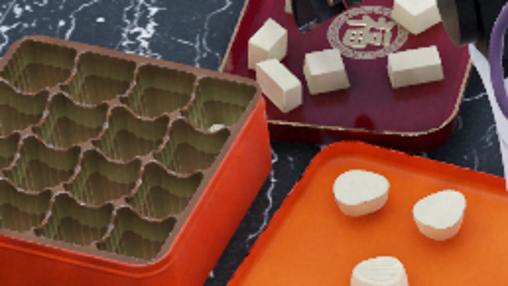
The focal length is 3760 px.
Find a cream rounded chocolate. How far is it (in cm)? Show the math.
Position in the image: (432, 210)
Edges: (413, 215), (464, 215)
Apparent size = 464 − 413 = 51 px
Actual size ≈ 3.3 cm
Distance = focal length × actual size ÷ apparent size = 3760 × 3.3 ÷ 51 = 243.3 cm
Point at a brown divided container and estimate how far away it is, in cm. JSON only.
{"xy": [67, 141], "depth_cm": 247.9}
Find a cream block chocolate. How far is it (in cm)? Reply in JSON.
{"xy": [420, 6], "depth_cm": 257.4}
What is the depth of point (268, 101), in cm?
252.9
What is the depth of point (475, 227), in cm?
242.8
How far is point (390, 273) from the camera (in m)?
2.372
